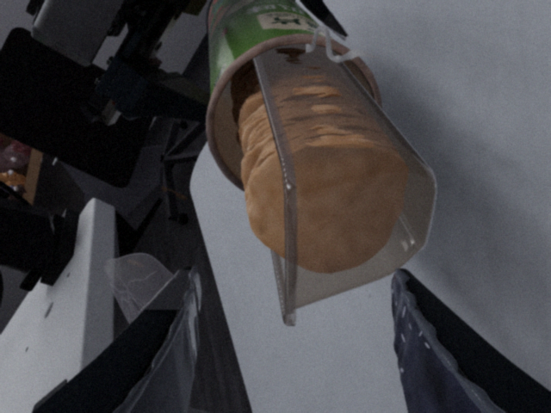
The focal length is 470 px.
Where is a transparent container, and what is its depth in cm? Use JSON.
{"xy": [307, 136], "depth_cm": 12.7}
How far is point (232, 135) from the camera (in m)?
0.23
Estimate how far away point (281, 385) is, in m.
0.29
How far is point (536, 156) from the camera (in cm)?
21.2
